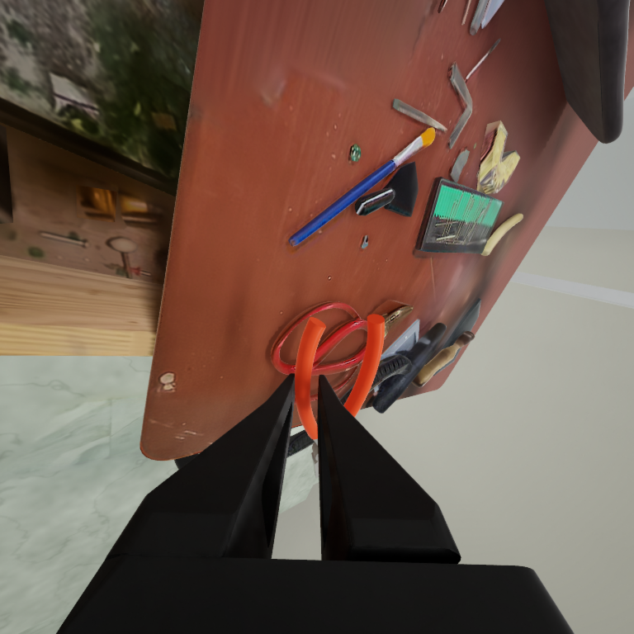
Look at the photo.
The distance from the camera to the spot at (x=319, y=349) is 18.0 cm.
The distance from the camera to the spot at (x=46, y=310) is 12.6 cm.
The distance from the camera to the paintbrush at (x=356, y=194) is 13.5 cm.
The distance from the camera to the dark grey slab at (x=468, y=324) is 36.9 cm.
The distance from the camera to the black brush at (x=403, y=197) is 15.6 cm.
The distance from the camera to the tool pouch at (x=601, y=92) is 15.6 cm.
The camera sees the spot at (x=101, y=7) at a depth of 15.0 cm.
From where the picture was taken, the green bur holder tray at (x=451, y=220) is about 20.7 cm away.
